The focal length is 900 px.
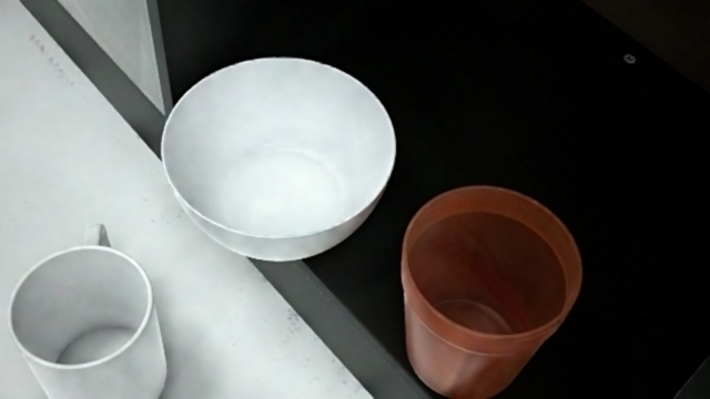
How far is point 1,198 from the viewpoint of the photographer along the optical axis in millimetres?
572

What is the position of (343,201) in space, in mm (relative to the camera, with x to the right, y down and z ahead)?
(-6, 1, 484)

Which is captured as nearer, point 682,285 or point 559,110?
point 682,285

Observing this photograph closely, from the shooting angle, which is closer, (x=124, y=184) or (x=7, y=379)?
(x=7, y=379)

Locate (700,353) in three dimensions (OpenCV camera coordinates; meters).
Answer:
(0.172, 0.076, 0.447)

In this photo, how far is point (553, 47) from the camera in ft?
1.870

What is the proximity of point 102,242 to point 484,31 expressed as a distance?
0.269 metres

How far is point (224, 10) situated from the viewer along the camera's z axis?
0.462 m

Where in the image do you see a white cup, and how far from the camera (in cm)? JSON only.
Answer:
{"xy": [83, 311], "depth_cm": 50.0}

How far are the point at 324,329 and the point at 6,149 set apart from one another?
9.97 inches

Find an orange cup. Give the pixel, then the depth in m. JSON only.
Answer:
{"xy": [480, 309], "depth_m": 0.450}

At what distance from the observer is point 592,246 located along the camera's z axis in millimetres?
481

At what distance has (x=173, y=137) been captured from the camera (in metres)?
0.456

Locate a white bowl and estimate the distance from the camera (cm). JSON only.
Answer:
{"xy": [288, 196], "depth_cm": 48.4}

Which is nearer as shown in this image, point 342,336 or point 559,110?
point 342,336

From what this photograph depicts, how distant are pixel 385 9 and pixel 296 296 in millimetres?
188

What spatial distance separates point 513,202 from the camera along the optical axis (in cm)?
39.6

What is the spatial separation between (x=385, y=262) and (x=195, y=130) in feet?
0.399

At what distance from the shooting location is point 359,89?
0.472 meters

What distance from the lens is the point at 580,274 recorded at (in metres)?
0.370
